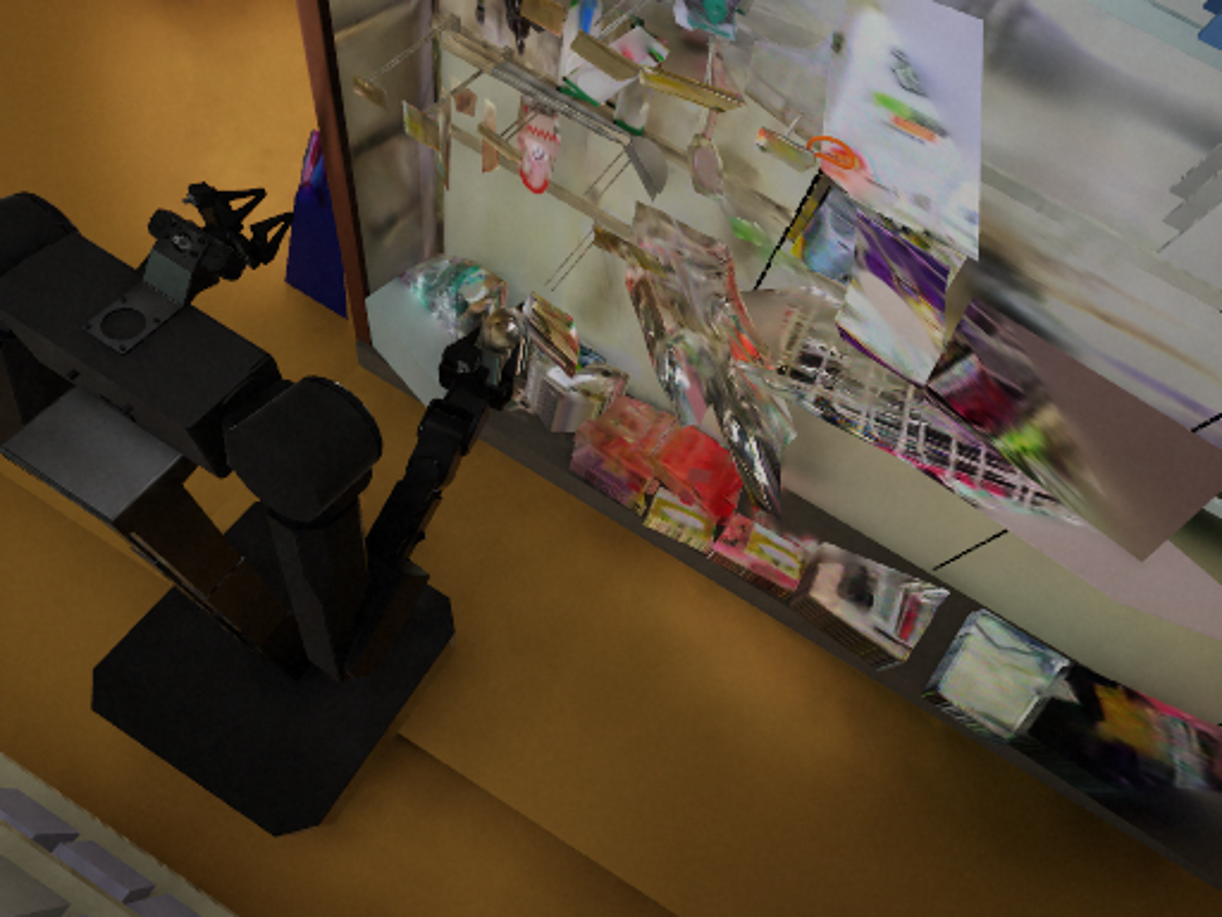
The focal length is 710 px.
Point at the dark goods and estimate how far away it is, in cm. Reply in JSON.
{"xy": [1070, 731], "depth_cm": 193.5}
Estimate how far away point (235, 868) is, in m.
1.633
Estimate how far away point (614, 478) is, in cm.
207.7
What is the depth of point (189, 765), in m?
1.498
